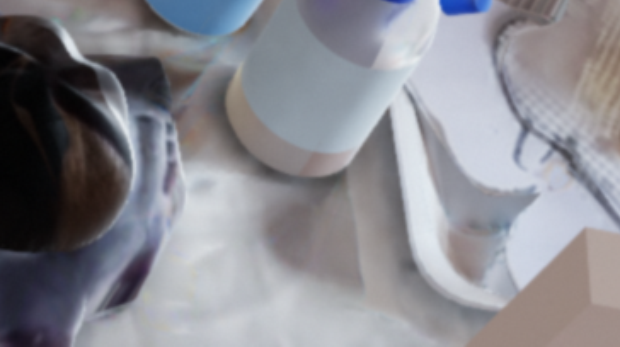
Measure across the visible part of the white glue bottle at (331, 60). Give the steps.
True span: about 6.1 cm
Opposite edges: (270, 18), (391, 101)
Span in pixels = sqrt((391 - 270)^2 + (101 - 18)^2) = 147 px
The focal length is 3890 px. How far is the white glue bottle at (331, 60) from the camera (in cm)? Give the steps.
Depth = focal length * true span / span in pixels = 3890 * 6.1 / 147 = 161.4 cm
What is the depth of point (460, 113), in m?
1.693
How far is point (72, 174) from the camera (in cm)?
152.7
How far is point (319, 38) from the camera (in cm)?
160.0
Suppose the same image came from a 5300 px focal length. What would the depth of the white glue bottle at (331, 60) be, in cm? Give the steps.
Depth = focal length * true span / span in pixels = 5300 * 6.1 / 147 = 219.9 cm
